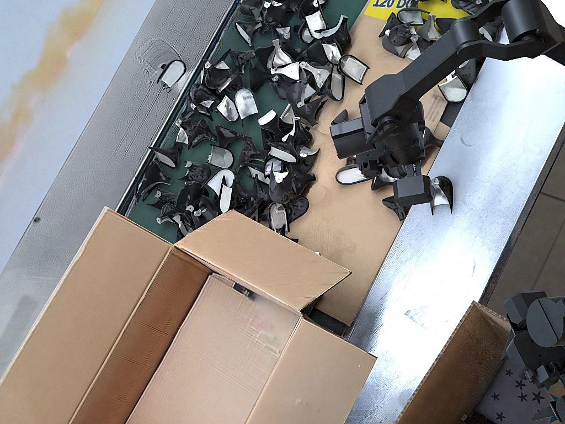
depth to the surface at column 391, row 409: 1.86 meters
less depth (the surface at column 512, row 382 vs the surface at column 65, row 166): The surface at column 512, row 382
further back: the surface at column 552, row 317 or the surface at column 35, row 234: The surface at column 35, row 234
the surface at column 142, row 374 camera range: 1.99 meters
